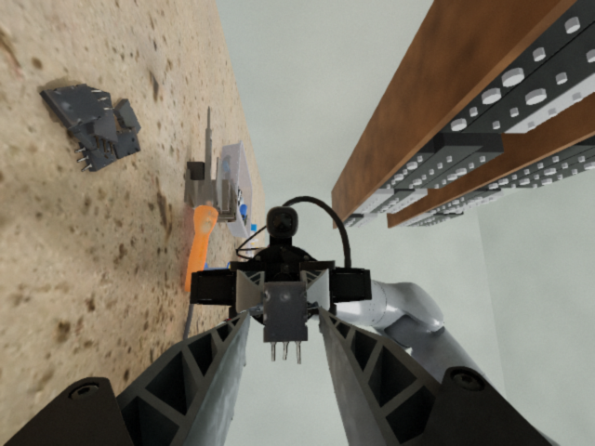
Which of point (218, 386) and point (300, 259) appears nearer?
point (218, 386)

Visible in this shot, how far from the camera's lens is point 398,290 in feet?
1.630

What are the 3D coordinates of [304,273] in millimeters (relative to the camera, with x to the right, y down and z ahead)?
(4, 29, 152)

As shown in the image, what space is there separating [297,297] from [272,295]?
1.1 centimetres

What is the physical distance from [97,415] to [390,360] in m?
0.066

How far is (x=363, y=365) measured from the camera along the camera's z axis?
0.085 m

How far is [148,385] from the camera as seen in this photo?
61 mm

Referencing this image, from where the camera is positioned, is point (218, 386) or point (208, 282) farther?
point (208, 282)

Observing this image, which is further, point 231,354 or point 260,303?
point 260,303

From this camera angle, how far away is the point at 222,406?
7.0 cm

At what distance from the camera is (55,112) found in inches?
5.75

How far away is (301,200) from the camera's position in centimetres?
30.9

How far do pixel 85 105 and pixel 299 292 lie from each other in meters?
0.167

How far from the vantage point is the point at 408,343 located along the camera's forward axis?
0.500m

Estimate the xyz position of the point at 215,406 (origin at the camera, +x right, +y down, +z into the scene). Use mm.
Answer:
(-20, 44, 64)

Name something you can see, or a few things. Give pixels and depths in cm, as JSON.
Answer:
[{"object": "dark grey transistor", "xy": [278, 323], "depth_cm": 11.6}, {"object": "orange soldering iron", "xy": [204, 225], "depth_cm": 34.2}]

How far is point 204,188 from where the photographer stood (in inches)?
13.95
